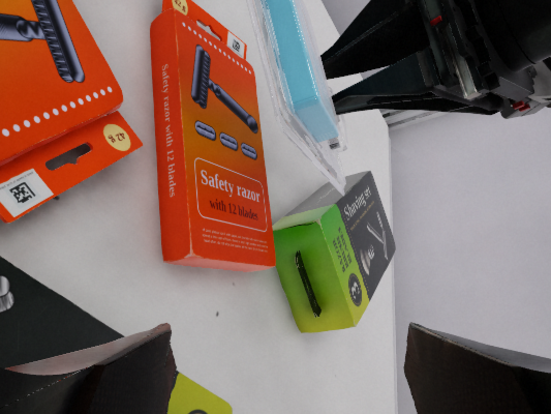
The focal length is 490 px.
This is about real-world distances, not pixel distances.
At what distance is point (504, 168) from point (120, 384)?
2.583 feet

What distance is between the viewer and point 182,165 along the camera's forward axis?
31.0 cm

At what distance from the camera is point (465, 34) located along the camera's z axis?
0.799 feet

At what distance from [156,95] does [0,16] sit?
122mm

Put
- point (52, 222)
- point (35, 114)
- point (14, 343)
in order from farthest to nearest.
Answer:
point (52, 222), point (35, 114), point (14, 343)

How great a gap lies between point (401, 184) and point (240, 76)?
0.526 m

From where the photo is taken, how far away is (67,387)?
2.68 inches

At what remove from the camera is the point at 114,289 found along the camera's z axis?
269 mm

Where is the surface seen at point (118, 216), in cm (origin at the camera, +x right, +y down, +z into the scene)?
(-9.0, 0.6, 28.4)

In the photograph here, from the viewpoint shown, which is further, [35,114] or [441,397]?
[35,114]

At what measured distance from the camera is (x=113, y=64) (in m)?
0.310

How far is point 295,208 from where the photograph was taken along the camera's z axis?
1.561ft

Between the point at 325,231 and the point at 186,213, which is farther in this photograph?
the point at 325,231

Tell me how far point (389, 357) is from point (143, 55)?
0.468m

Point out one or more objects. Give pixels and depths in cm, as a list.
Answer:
- orange shaving razor box (202, 230): 30.8 cm

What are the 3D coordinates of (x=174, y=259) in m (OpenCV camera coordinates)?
(-0.062, 0.032, 0.300)

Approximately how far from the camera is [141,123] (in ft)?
1.047

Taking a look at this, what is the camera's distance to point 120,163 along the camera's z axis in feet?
0.969
